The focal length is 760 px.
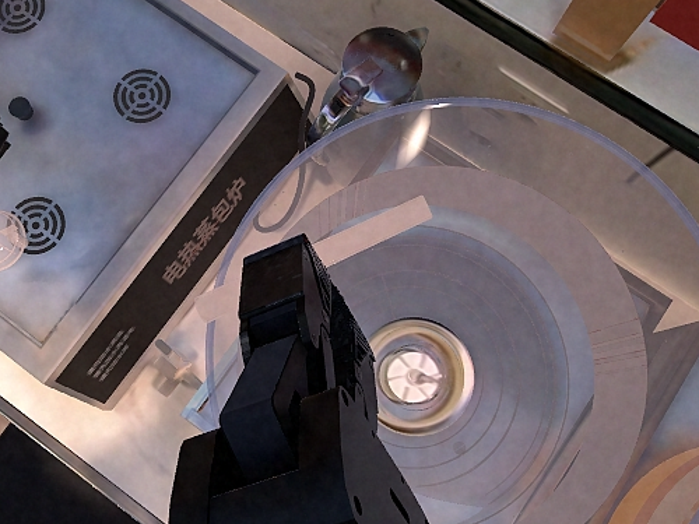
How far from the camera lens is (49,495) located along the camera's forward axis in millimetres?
1485

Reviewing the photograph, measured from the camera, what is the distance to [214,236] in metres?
0.965

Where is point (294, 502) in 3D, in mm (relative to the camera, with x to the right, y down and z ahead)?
(-15, 63, 200)

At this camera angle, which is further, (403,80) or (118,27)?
(118,27)

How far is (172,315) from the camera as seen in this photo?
0.972 m

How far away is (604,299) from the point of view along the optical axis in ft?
1.995

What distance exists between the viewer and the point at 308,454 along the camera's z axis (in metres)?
0.208

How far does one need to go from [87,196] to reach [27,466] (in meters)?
0.831

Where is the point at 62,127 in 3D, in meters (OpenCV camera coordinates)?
(-0.358, -0.168, 0.925)

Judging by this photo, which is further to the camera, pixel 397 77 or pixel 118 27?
pixel 118 27

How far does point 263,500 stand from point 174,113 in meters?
0.795

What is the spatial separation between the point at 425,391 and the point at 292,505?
1.726ft

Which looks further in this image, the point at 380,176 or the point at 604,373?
the point at 604,373

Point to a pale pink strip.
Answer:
(343,243)

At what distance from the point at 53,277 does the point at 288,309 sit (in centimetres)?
69.6

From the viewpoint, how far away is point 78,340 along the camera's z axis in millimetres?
860

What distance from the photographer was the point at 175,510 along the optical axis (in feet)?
0.699

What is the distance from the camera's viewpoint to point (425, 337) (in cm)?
72.9
